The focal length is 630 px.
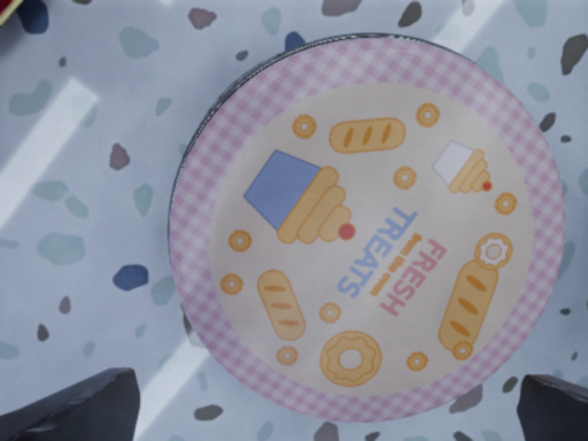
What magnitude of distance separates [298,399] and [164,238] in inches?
3.77

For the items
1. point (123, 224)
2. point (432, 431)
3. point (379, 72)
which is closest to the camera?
point (379, 72)

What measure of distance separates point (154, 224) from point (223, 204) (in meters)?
0.08

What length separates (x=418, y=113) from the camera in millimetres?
198

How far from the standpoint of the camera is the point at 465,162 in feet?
0.67

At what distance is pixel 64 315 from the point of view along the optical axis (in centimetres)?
27.7

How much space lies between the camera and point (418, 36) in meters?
0.27

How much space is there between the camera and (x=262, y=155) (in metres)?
0.20

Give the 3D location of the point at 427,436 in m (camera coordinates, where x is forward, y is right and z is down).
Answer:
(0.316, 0.067, 0.108)

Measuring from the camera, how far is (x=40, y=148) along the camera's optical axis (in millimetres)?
259

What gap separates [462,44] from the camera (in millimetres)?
271

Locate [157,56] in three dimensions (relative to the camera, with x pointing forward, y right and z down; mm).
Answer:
(257, -55, -67)

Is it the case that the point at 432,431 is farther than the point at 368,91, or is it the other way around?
the point at 432,431

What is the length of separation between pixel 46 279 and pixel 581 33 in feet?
0.84

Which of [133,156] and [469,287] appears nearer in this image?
[469,287]

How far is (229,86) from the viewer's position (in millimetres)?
260

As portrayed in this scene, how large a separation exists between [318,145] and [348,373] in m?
0.08
